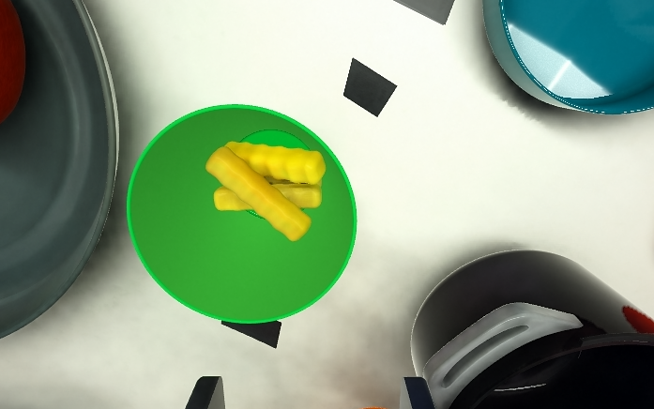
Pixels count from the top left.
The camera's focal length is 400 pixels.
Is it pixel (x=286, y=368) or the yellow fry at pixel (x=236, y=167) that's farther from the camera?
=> Pixel (x=286, y=368) is the more distant one.
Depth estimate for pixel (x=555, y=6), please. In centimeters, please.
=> It's roughly 18.6 centimeters from the lens.
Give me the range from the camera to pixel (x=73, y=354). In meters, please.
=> It's roughly 0.243 meters from the lens.
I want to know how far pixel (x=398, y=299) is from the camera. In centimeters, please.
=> Pixel (x=398, y=299) sits about 23.1 centimeters away.
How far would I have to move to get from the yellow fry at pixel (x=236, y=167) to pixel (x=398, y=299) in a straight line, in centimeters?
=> My estimate is 12.4 centimeters.
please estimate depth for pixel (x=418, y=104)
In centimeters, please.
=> 20.1 centimeters, roughly.
